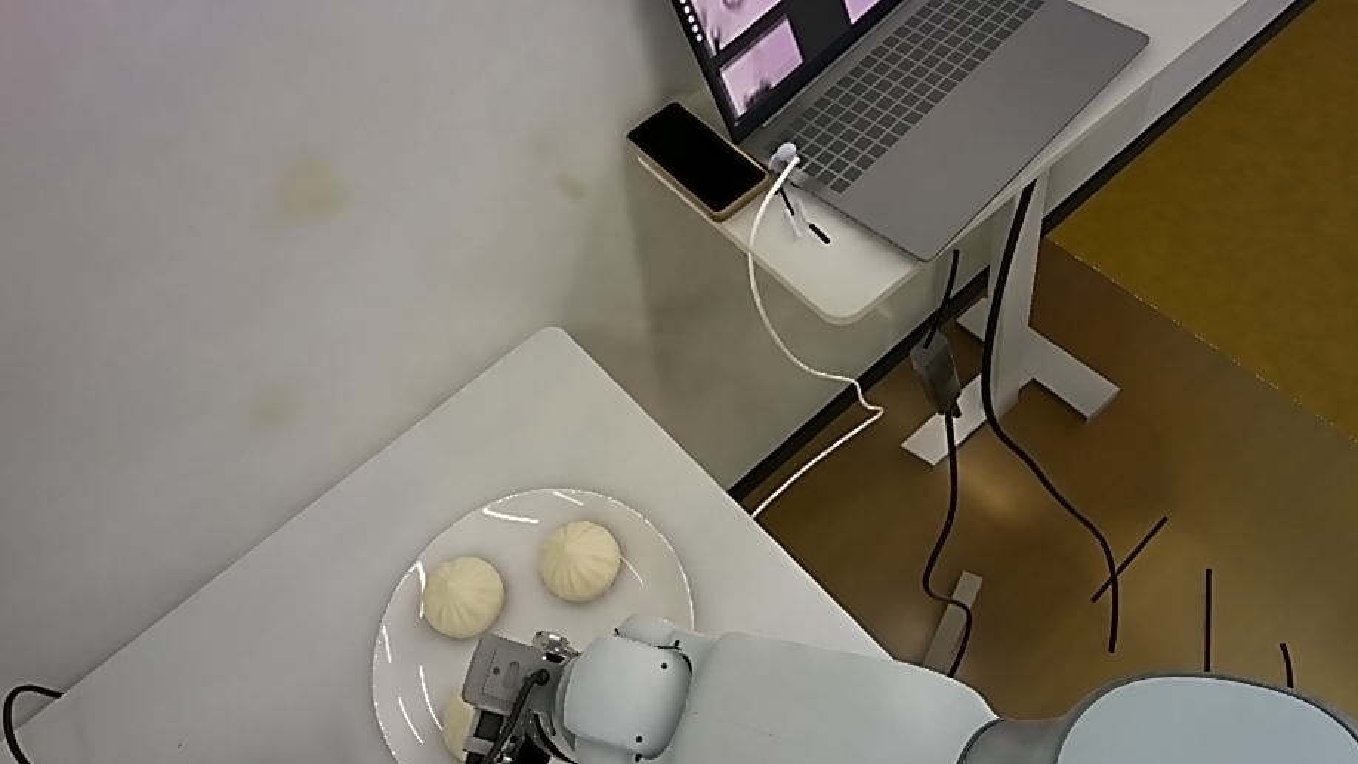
From this photo, how wide is the white baozi seen at (573, 558)?
1: 12mm
2: 76mm
3: 22mm
4: 41mm
=> 2
At what distance from the camera does the white baozi seen at (573, 558) appear?
1: 900mm
2: 498mm
=> 1
Along the viewing direction, how far away is the phone seen at (694, 171)?
1: 967mm
2: 1789mm
=> 1
